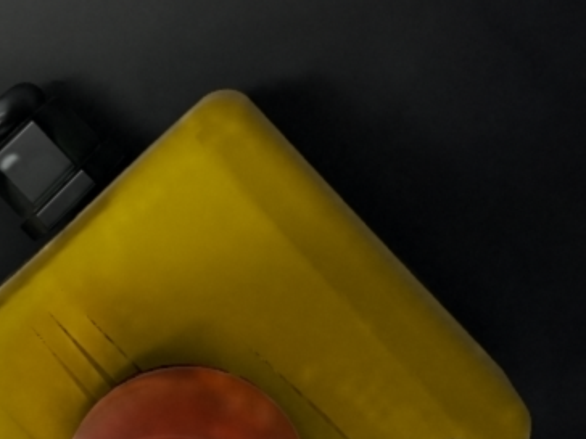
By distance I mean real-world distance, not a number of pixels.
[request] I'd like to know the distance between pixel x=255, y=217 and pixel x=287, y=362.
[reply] 2.2cm
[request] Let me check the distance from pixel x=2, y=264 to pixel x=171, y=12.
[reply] 6.0cm
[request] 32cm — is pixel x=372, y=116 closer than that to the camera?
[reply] yes
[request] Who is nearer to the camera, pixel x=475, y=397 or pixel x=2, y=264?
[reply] pixel x=475, y=397
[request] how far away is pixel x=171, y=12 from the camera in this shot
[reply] 22.1cm
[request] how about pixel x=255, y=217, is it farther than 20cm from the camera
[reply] no
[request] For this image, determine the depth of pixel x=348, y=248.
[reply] 17.6cm
